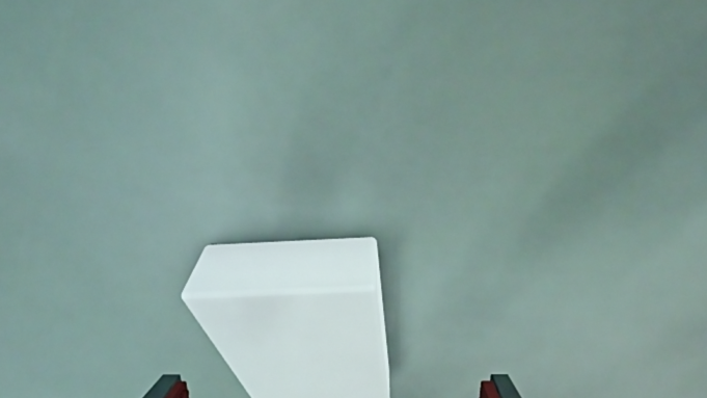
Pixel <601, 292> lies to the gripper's right.
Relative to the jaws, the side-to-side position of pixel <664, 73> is 3 inches to the right.
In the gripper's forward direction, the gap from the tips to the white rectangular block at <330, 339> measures 1 inch.
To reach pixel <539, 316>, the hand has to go right.
